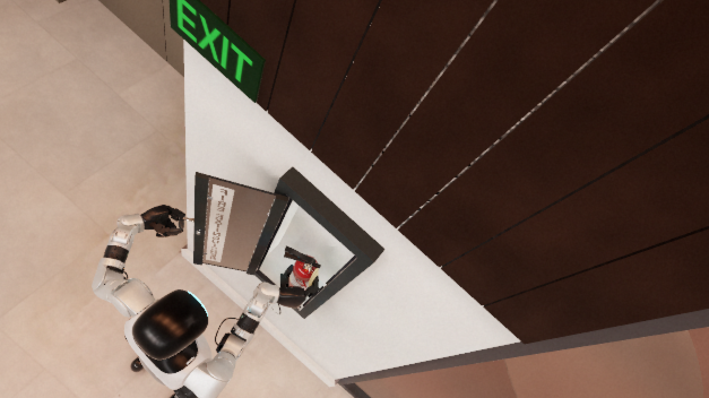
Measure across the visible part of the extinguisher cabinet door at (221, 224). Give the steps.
True size ~ 21.7 cm
Endpoints: (194, 217), (271, 238)
Size in pixels = sqrt((271 - 194)**2 + (238 - 217)**2) = 80 px
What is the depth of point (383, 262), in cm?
103.3
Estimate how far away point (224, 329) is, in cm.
210.0
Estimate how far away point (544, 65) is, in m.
0.487
